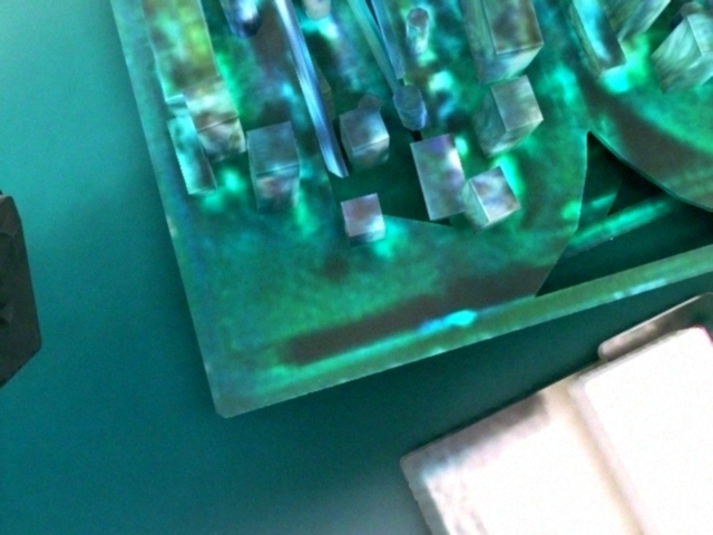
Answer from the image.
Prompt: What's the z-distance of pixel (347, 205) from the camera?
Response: I'd say 13.9 centimeters.

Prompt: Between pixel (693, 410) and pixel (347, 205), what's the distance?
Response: About 7.9 centimeters apart.

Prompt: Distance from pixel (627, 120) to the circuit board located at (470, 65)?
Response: 3.4 centimeters or so.

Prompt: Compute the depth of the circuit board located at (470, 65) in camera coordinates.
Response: 15.0 centimeters, roughly.

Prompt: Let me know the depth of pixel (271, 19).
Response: 15.4 centimeters, roughly.

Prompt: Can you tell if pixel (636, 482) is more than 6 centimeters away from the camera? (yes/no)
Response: Yes

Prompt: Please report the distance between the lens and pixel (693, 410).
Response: I'd estimate 14.0 centimeters.

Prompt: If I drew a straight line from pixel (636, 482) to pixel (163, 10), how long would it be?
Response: Straight line: 13.0 centimeters.

